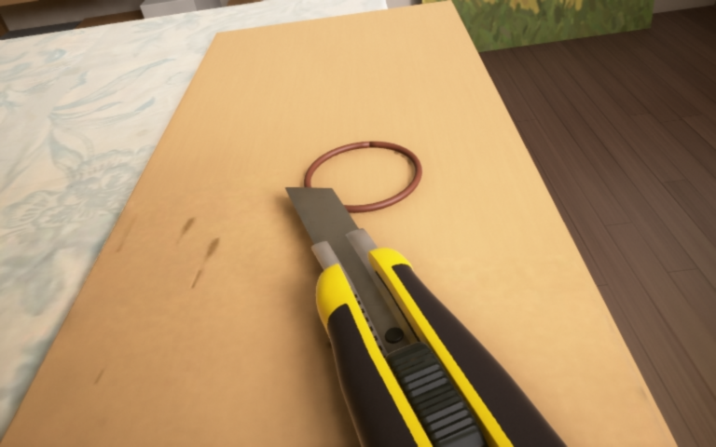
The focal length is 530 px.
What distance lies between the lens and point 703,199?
1.342m

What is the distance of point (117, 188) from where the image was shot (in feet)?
0.901

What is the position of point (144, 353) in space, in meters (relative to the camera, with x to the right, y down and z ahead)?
(-0.073, 0.045, 0.182)

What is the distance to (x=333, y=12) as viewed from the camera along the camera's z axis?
0.447m

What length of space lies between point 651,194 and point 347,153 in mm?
1361

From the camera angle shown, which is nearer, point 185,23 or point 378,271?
point 378,271

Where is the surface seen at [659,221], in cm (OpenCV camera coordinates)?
(74.3, -0.6, 130.3)

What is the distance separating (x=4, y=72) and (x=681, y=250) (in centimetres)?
131.6

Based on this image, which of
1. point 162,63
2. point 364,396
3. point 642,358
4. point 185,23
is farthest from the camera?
point 642,358

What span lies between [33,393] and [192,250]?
0.075 meters

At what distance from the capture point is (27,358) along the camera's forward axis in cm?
19.2

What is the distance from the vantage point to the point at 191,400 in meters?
0.165

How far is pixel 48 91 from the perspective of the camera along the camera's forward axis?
0.391 m

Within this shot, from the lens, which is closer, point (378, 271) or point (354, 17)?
point (378, 271)

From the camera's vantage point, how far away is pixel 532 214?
21.1 cm

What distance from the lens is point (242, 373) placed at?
17.0cm

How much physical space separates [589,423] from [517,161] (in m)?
0.128

